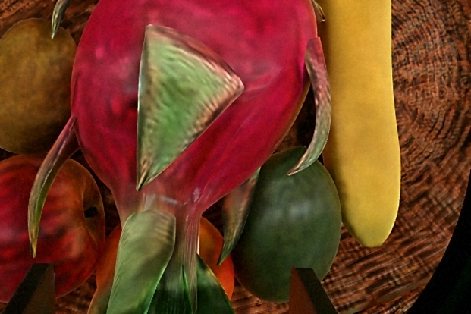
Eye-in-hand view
Along where the gripper points, the separation between its tips and the spot at pixel [218, 224] is 93 millimeters.
To be level with the spot at pixel [1, 240], the gripper must still advance 17 millimeters.
Depth-wise, along the approach, the spot at pixel [66, 132] lies in front of the fingers by 11 millimeters.
Laterally, the spot at pixel [66, 132] lies away from the gripper tips by 43 millimeters left.
In the left-right direction, the spot at pixel [218, 224] is displaced from the claw by 25 millimeters right.
